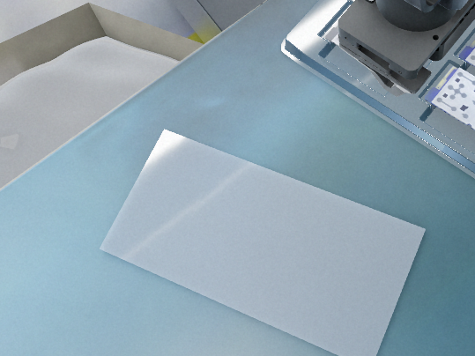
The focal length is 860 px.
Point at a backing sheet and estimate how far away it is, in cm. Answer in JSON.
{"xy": [237, 256], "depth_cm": 73.7}
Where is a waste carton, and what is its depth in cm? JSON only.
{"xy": [32, 48], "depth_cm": 123.4}
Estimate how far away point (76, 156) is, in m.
0.81
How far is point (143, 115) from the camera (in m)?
0.82
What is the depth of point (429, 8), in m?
0.52
